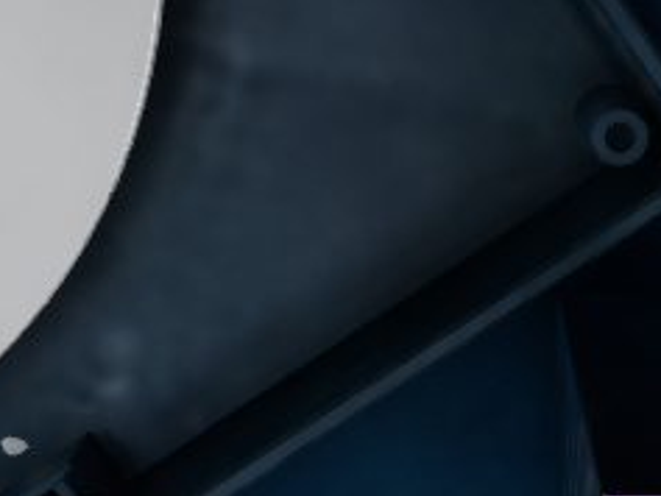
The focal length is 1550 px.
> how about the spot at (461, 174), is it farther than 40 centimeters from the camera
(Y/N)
N
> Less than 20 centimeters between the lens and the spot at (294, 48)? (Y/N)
N
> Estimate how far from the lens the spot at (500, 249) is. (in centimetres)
28 centimeters
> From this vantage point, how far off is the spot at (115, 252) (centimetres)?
29 centimeters
